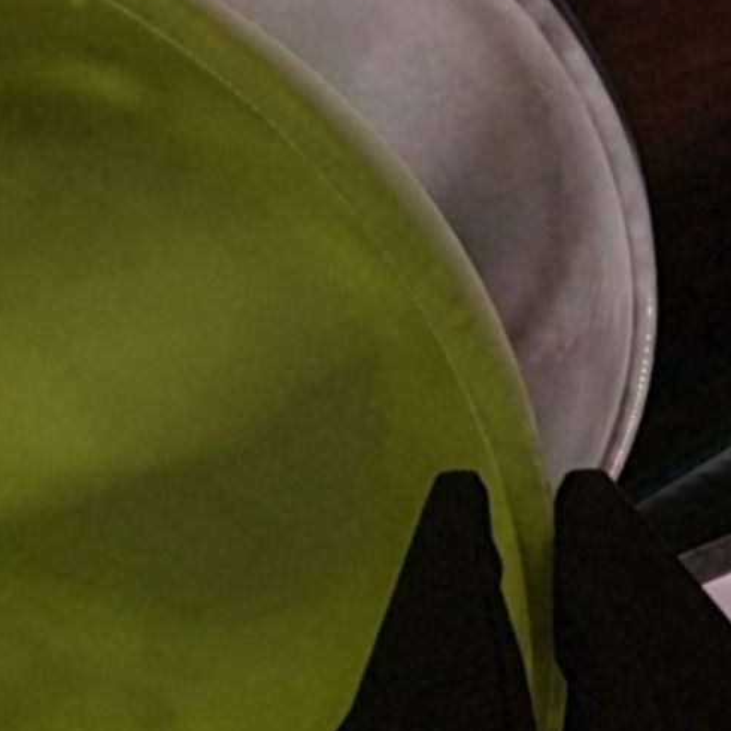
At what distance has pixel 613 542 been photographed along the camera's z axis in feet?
0.249

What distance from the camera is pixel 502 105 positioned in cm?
17.3

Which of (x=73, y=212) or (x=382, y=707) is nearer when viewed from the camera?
(x=382, y=707)

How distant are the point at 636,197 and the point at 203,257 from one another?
48mm

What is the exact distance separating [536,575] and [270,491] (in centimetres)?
6.4

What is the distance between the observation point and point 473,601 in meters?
0.069

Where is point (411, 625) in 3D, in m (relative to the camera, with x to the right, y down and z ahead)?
(0.003, 0.016, 0.067)

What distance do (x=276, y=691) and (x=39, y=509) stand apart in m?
0.039

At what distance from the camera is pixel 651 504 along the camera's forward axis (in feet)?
0.537

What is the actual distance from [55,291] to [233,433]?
27mm

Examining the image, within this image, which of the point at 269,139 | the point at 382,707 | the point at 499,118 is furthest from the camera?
the point at 499,118

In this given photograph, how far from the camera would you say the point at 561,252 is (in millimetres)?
177

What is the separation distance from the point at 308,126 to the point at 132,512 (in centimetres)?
8.4

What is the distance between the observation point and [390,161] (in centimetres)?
8.0

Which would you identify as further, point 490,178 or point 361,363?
point 490,178

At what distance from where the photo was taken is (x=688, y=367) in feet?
0.634

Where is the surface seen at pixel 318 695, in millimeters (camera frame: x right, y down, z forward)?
(-6, 40, 134)

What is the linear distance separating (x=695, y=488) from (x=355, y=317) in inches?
2.61

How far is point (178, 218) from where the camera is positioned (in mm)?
127

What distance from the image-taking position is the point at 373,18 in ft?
0.566

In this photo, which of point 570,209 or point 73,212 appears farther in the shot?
point 570,209

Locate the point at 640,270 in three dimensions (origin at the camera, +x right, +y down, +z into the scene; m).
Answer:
(0.030, -0.010, 0.123)

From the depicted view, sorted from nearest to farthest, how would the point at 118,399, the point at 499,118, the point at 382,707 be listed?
1. the point at 382,707
2. the point at 118,399
3. the point at 499,118
